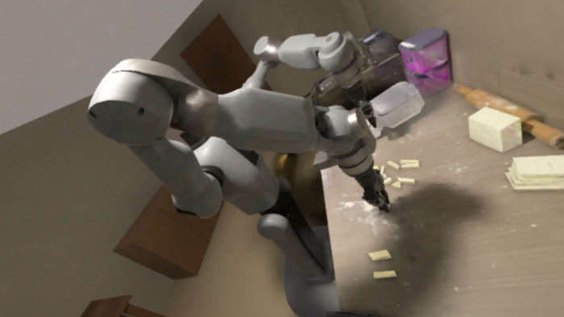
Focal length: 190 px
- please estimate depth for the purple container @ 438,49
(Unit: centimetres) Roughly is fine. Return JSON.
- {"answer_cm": 69}
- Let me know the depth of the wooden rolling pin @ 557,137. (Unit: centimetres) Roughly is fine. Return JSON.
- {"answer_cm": 45}
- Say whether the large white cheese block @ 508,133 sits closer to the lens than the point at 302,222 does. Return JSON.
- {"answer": true}
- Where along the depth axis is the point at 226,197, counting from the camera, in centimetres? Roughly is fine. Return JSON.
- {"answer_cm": 70}
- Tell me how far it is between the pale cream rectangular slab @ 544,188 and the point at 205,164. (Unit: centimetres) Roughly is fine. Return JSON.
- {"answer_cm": 81}
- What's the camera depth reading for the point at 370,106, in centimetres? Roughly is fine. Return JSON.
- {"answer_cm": 63}
